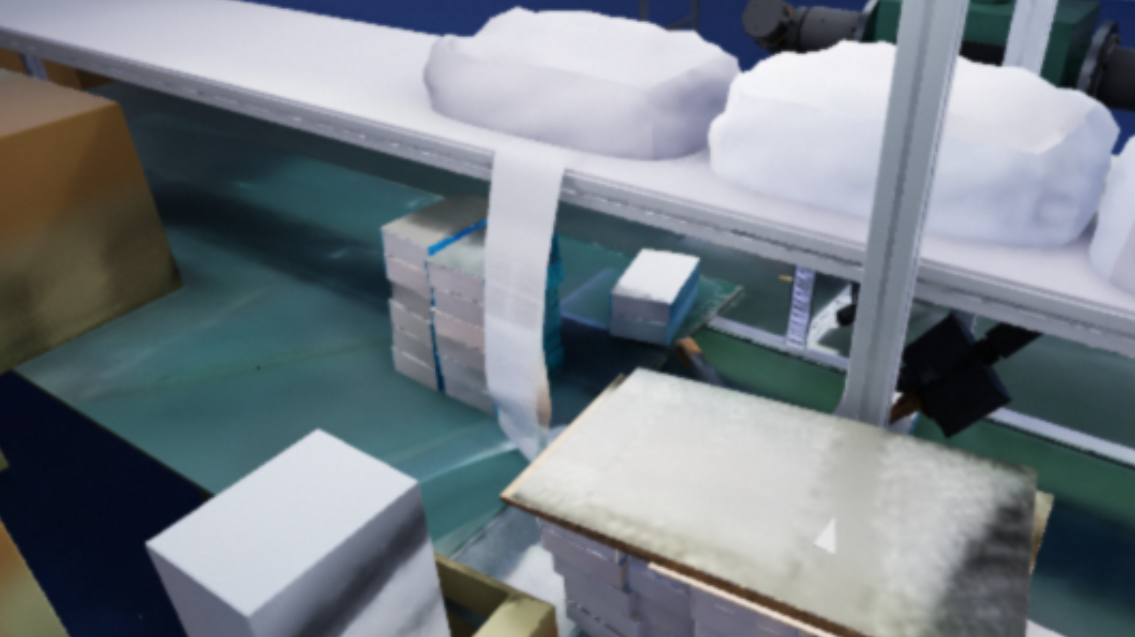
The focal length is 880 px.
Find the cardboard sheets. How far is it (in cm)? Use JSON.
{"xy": [649, 434], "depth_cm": 94.5}
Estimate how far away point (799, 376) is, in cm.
145.3
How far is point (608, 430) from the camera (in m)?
0.96
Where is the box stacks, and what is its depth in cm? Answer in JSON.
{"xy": [423, 361], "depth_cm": 140.5}
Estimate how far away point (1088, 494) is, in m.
1.21
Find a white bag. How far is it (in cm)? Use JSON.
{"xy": [672, 91], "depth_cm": 103.9}
